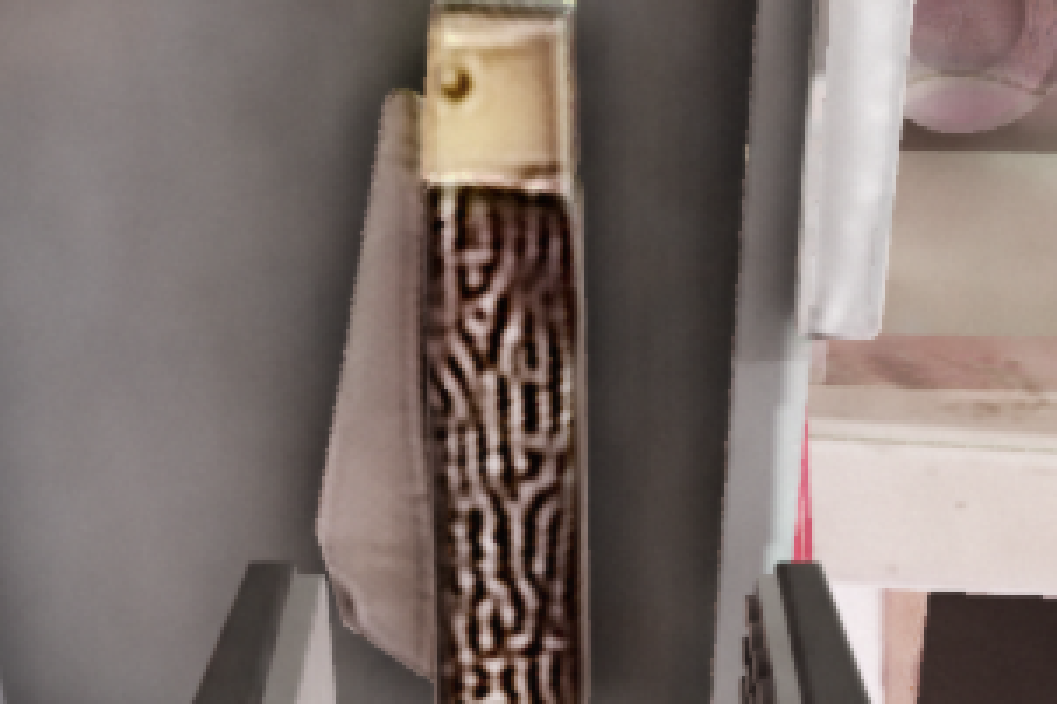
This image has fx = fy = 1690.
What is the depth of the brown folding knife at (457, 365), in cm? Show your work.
Actual size ≈ 3.0 cm
Endpoints: (343, 367), (584, 364)
Size in pixels = √((584 - 343)² + (367 - 364)²) = 241 px
Distance from the camera = focal length × actual size / size in pixels = 1690 × 3.0 / 241 = 21.0 cm
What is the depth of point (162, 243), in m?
0.204
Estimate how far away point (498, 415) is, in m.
0.198
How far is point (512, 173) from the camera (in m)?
0.185
